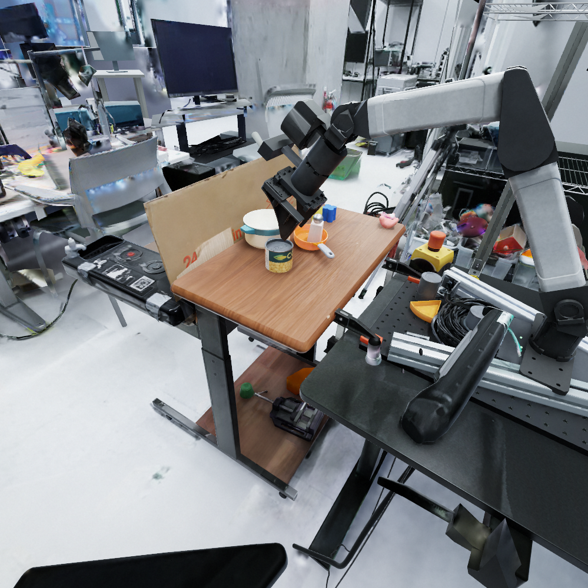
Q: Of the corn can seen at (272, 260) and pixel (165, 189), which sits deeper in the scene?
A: pixel (165, 189)
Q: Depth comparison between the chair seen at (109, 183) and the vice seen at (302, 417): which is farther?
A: chair
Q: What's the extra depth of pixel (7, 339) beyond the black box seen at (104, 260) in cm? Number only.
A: 68
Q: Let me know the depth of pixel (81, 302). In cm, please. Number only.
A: 188
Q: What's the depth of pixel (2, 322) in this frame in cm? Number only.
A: 174
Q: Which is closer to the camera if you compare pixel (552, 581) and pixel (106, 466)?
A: pixel (552, 581)
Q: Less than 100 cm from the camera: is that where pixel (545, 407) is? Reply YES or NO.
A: YES
